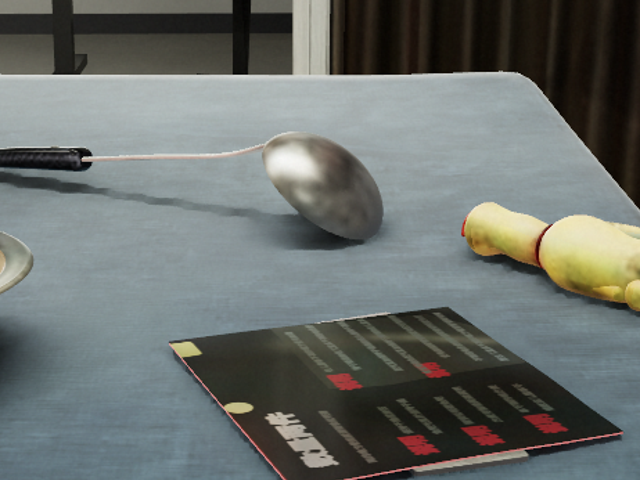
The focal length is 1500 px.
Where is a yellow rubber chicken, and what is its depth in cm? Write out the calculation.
Pixel: (603, 245)
Edge pixels: (585, 295), (607, 221)
Apparent span = √((607 - 585)² + (295 - 221)²) = 77 px
Physical span ≈ 3.4 cm
Depth = focal length · physical span / apparent span = 1500 · 3.4 / 77 = 66.2 cm
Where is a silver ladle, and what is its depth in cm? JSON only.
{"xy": [310, 173], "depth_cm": 71.6}
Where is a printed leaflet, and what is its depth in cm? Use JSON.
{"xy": [452, 372], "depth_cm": 55.2}
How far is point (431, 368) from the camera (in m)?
0.56
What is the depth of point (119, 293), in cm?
65.1
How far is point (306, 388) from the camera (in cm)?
54.0
